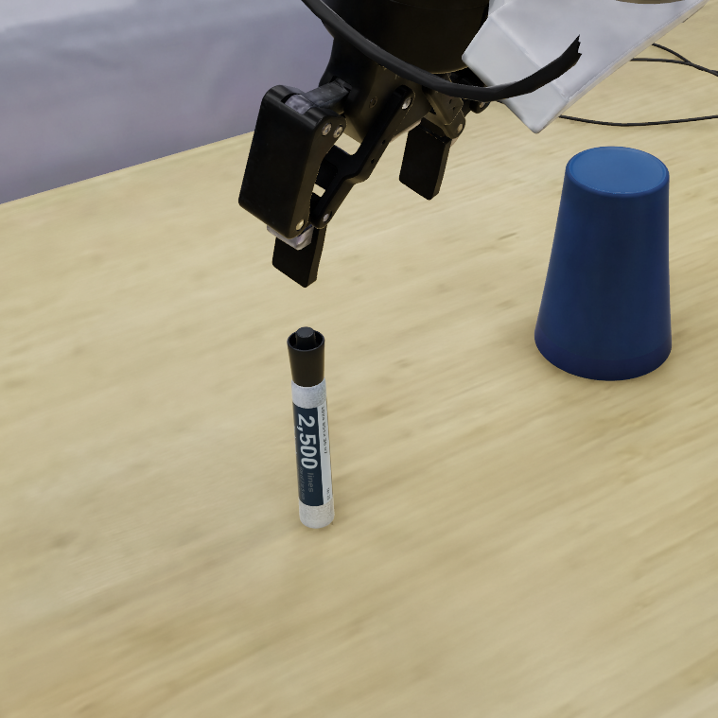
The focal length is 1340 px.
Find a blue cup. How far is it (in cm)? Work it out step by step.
Location: (603, 330)
Endpoints: (603, 146), (603, 380)
Span in pixels = 380 - 146 = 234 px
Physical span ~ 13.9 cm
Distance = focal length * physical span / span in pixels = 1340 * 13.9 / 234 = 79.6 cm
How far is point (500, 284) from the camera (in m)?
0.89
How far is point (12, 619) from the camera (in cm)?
64.9
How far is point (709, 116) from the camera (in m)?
1.07
